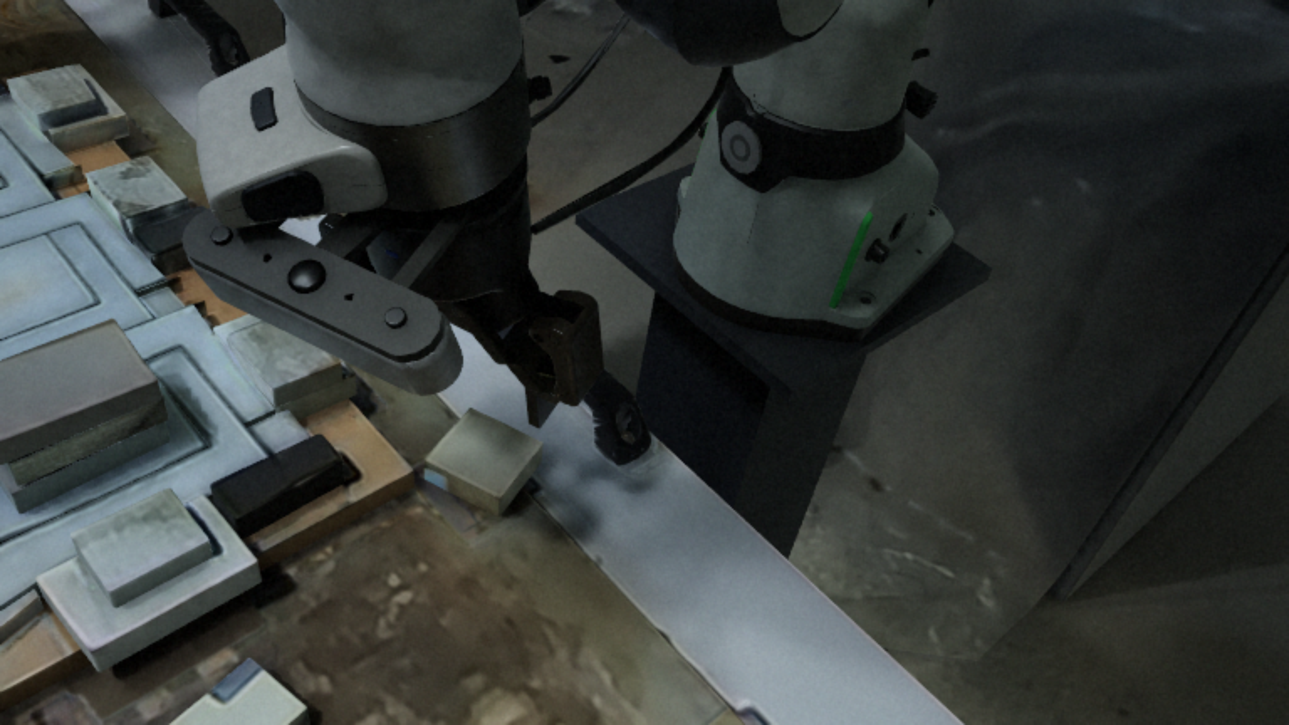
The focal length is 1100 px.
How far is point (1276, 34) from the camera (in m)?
1.150
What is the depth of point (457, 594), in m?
0.594
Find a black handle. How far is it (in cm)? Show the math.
Location: (621, 413)
Opposite edges: (592, 425), (639, 406)
Size in pixels = √((639 - 592)² + (425 - 406)²) = 51 px
Actual size ≈ 3.1 cm
Depth = focal length × actual size / size in pixels = 1100 × 3.1 / 51 = 66.9 cm
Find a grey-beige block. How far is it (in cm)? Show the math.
Location: (490, 452)
Opposite edges: (441, 439), (525, 482)
Size in pixels = √((525 - 441)² + (482 - 439)²) = 94 px
Actual size ≈ 5.5 cm
Depth = focal length × actual size / size in pixels = 1100 × 5.5 / 94 = 64.4 cm
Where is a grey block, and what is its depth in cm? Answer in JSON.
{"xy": [83, 381], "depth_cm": 55.9}
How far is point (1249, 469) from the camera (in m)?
2.064
